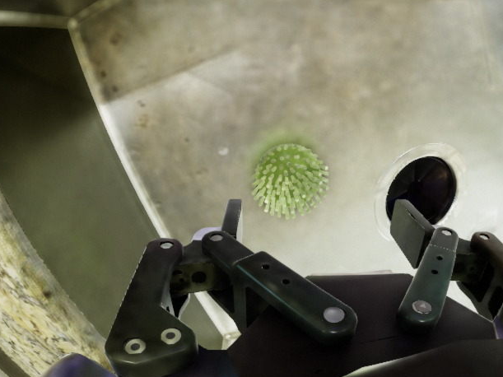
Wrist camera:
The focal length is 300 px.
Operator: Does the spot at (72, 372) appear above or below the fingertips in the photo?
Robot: below
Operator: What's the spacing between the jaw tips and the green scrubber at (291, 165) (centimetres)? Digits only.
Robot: 6.6
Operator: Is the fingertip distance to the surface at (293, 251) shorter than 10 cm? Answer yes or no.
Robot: no
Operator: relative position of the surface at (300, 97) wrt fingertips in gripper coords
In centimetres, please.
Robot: 0.2 left; 5.5 up; 8.9 forward
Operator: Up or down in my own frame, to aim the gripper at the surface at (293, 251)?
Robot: down
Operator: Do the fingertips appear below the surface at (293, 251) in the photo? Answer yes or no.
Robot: no
